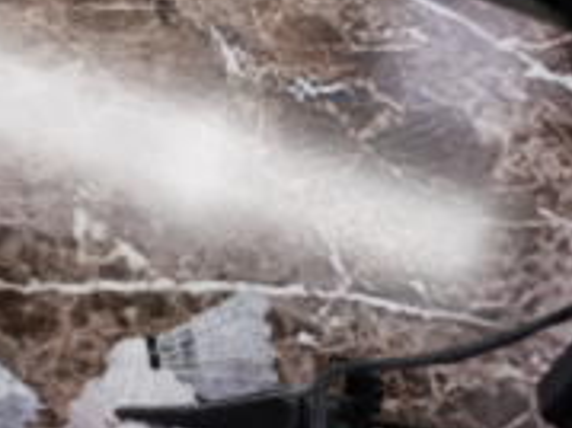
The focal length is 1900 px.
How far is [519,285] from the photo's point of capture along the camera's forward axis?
1006 mm

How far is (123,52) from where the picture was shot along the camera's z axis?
97.2 cm

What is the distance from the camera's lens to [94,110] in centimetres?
95.6

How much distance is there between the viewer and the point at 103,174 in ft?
3.106

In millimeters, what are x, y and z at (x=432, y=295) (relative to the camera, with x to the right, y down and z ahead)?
(77, 42, 987)

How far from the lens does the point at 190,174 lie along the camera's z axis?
3.158 feet

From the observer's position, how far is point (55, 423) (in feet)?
2.945

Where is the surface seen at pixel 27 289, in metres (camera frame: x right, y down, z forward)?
(-0.124, 0.036, 0.914)

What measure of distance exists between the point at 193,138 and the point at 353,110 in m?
0.092

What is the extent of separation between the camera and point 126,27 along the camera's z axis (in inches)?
38.46

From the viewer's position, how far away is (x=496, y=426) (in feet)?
3.199

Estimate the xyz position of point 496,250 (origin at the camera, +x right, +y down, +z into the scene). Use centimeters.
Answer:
(11.2, 1.9, 100.8)

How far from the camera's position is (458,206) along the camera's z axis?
1.009m
